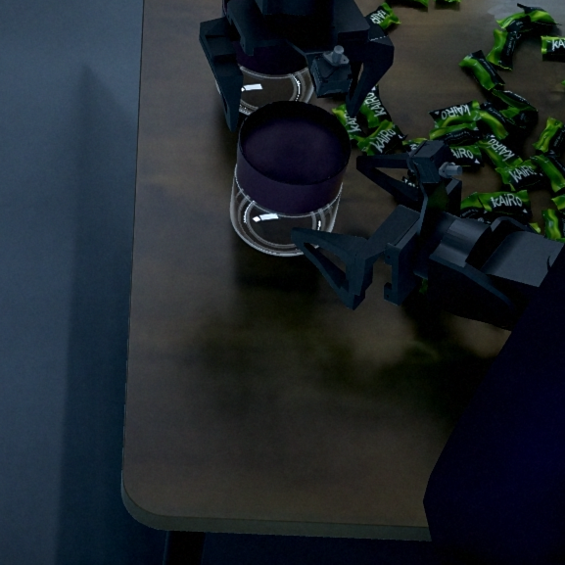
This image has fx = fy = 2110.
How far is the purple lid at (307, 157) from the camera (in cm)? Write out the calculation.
Real span ≈ 9.2 cm
Edge pixels: (236, 157), (349, 157)
Span in pixels = 349 - 236 = 113 px
Distance from the camera = focal length * real span / span in pixels = 2110 * 9.2 / 113 = 171.8 cm
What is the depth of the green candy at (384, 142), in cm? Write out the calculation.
Real span ≈ 2.1 cm
Edge pixels: (375, 132), (390, 149)
Span in pixels = sqrt((390 - 375)^2 + (149 - 132)^2) = 23 px
Distance from the camera = focal length * real span / span in pixels = 2110 * 2.1 / 23 = 192.7 cm
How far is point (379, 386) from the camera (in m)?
1.71
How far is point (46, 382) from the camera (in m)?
2.57
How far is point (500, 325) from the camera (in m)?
1.68
